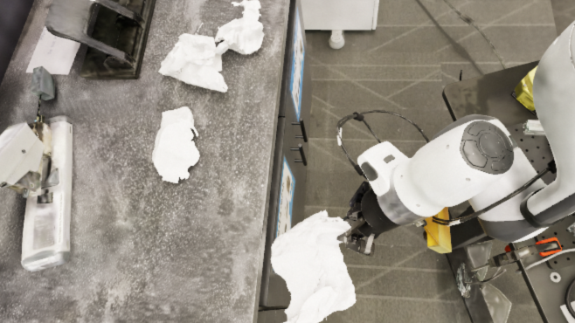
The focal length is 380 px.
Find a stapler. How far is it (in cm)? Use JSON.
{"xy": [36, 175], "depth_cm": 69.1}
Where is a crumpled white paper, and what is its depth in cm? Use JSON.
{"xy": [308, 282], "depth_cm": 70.1}
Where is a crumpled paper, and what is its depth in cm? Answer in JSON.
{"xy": [177, 135], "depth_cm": 71.6}
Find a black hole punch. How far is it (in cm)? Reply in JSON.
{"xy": [117, 58], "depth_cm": 77.1}
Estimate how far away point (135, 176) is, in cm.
73.9
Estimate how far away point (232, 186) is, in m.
0.717
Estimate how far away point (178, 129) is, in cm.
71.8
